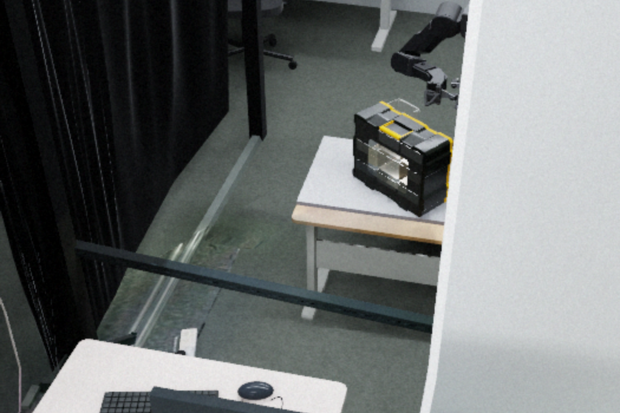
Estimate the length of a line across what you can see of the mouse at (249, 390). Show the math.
Physical size ≈ 10.1 cm
Edge pixels: (237, 390), (273, 390)
Size in pixels = 273 - 237 = 36 px
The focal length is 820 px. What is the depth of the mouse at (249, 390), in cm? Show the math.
Distance = focal length · physical size / size in pixels = 820 · 10.1 / 36 = 230.1 cm
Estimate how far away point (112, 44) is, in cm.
315.7
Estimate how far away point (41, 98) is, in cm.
238.9
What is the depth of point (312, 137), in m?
4.820
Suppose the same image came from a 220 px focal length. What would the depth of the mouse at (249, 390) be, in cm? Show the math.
Distance = focal length · physical size / size in pixels = 220 · 10.1 / 36 = 61.7 cm
